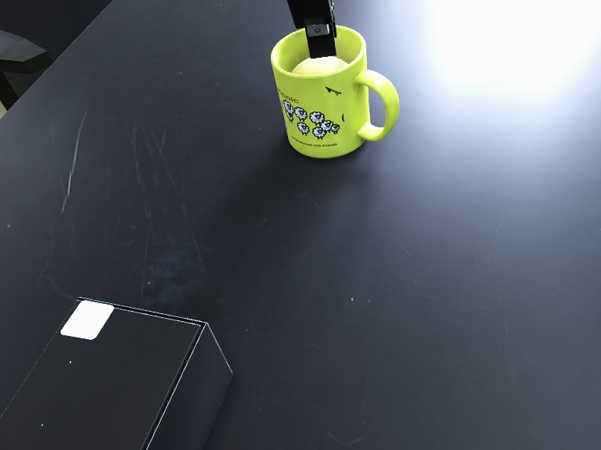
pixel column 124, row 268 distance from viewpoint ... 49.7 centimeters
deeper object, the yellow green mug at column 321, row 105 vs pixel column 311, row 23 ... The yellow green mug at column 321, row 105
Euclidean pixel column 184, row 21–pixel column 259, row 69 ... 18.7 centimeters
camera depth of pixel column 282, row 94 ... 52.0 centimeters
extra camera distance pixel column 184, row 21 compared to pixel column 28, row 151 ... 15.3 centimeters
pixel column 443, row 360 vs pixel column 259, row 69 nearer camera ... Pixel column 443, row 360
